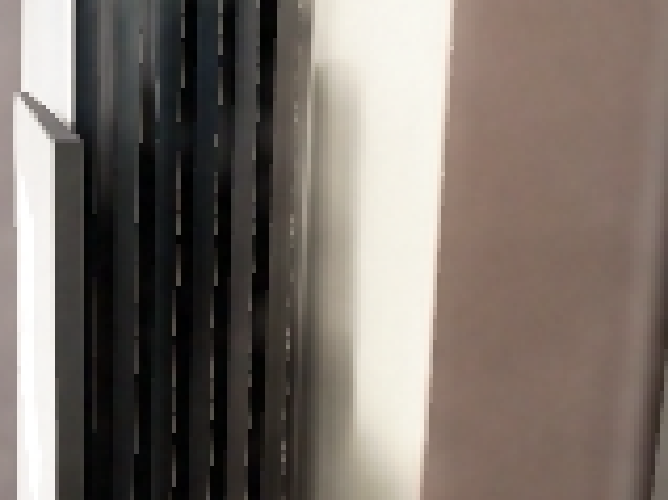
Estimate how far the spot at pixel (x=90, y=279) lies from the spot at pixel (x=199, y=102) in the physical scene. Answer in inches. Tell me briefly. About 0.9 inches apart.
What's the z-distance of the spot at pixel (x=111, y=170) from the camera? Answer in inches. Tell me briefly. About 7.9 inches from the camera.
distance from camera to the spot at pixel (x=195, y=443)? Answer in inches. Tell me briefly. About 8.0 inches.
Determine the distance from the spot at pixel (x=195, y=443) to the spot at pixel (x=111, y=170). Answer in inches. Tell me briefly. Looks like 1.3 inches.
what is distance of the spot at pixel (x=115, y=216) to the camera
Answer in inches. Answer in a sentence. It's roughly 7.7 inches from the lens.
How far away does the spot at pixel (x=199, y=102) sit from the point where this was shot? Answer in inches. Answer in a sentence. It's 7.7 inches away.
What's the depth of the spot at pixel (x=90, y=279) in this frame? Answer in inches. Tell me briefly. Approximately 7.9 inches.
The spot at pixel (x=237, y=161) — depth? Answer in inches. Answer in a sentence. It's roughly 7.9 inches from the lens.
